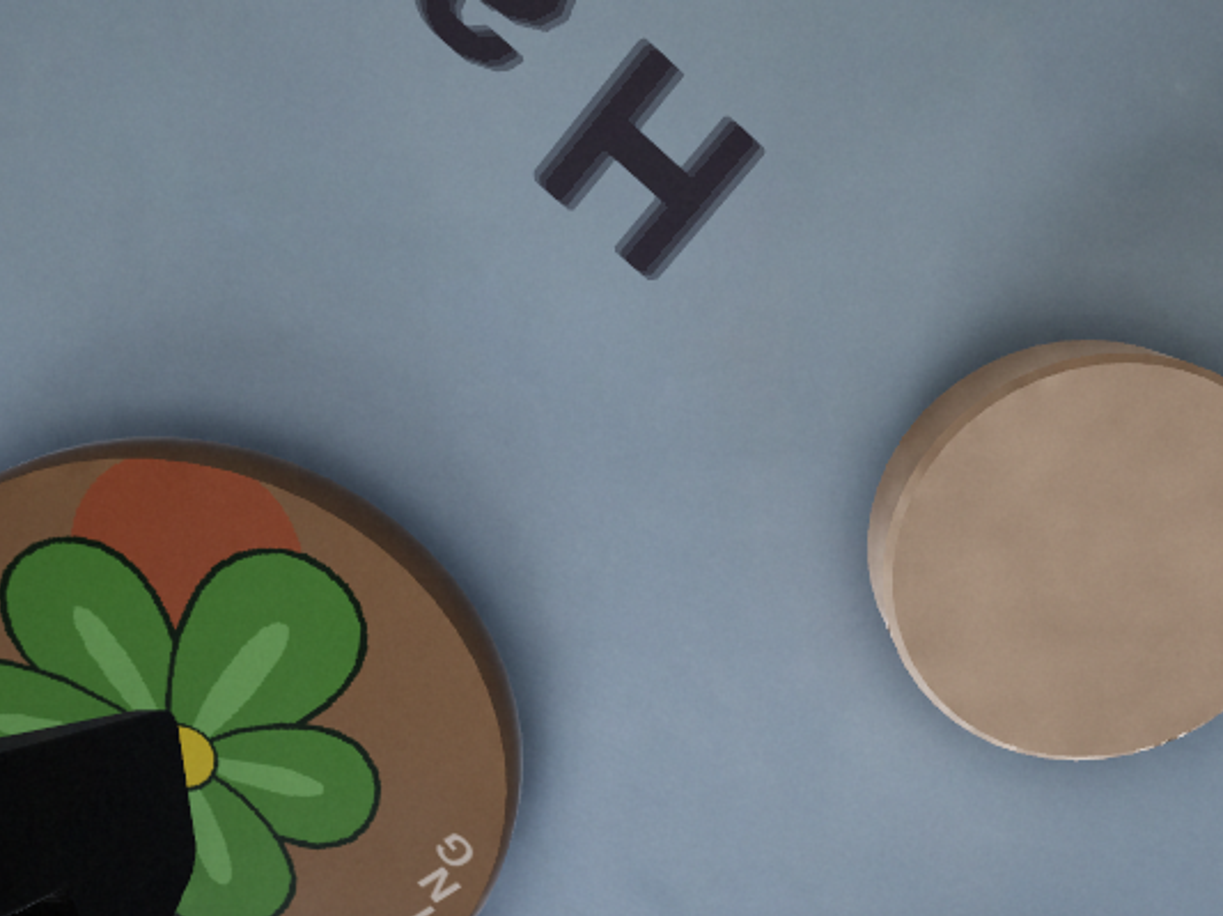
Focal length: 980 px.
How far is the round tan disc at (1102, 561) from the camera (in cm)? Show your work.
Actual span: about 5.8 cm
Opposite edges: (1008, 354), (1182, 736)
Span in the image = sqrt((1182 - 1008)^2 + (736 - 354)^2) = 420 px
Depth = focal length * actual span / span in the image = 980 * 5.8 / 420 = 13.5 cm
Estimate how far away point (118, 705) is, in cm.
14.0
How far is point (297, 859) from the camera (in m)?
0.15
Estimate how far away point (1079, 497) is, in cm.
12.6
